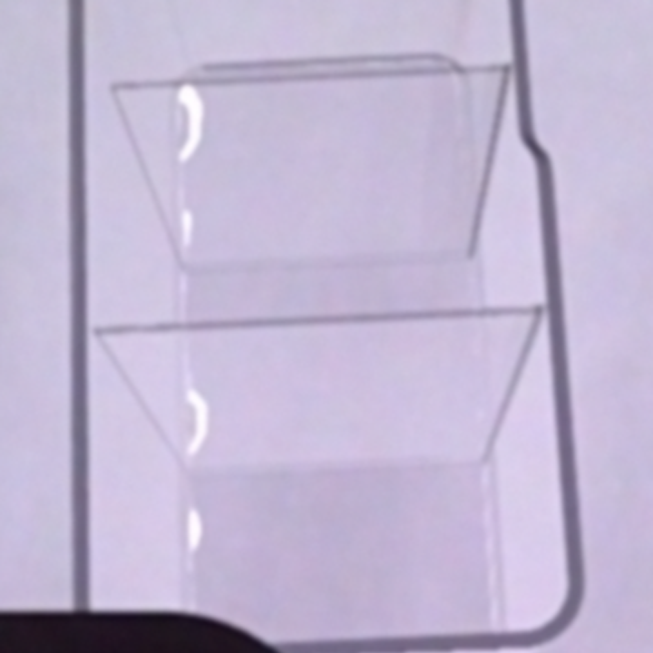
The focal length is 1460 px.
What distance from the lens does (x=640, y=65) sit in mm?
302

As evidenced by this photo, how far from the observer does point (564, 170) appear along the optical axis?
11.66 inches

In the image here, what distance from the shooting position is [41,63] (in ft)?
1.006

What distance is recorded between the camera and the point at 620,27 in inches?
12.01

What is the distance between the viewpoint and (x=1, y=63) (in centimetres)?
30.7

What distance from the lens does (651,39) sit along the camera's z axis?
0.997 ft

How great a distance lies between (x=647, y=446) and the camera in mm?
279
